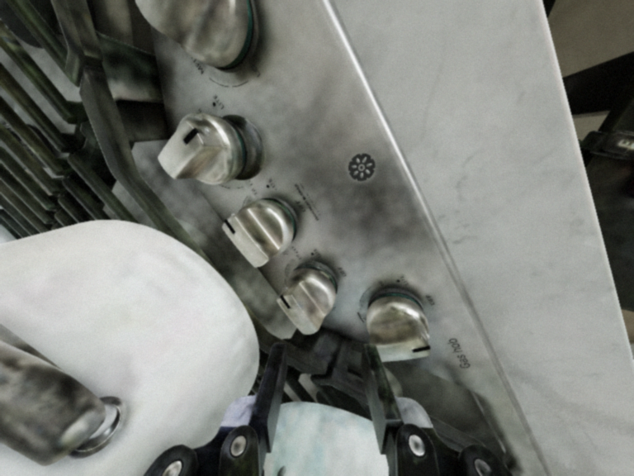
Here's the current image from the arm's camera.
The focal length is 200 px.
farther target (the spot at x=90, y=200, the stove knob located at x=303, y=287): The spot at x=90, y=200
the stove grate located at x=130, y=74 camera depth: 13.0 cm
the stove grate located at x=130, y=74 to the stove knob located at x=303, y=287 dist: 18.4 cm
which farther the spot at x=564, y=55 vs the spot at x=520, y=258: The spot at x=564, y=55
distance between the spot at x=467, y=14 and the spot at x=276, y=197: 13.5 cm
